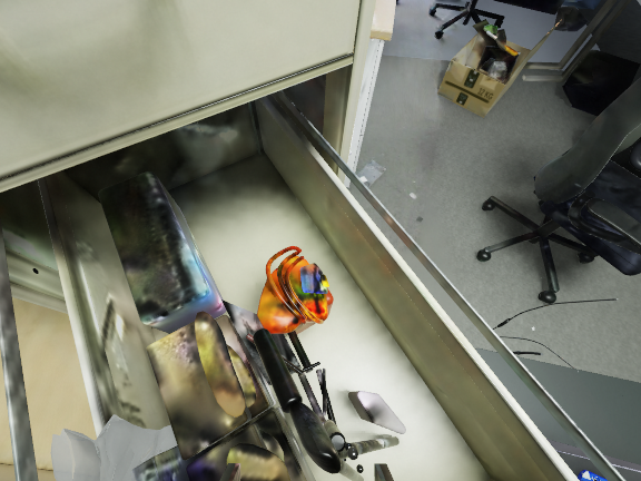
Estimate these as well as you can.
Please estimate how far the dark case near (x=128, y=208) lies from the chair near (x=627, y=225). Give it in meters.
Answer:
Roughly 1.556 m.
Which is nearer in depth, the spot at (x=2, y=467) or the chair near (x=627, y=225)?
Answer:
The spot at (x=2, y=467).
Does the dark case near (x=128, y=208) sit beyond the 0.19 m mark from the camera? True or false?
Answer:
True.
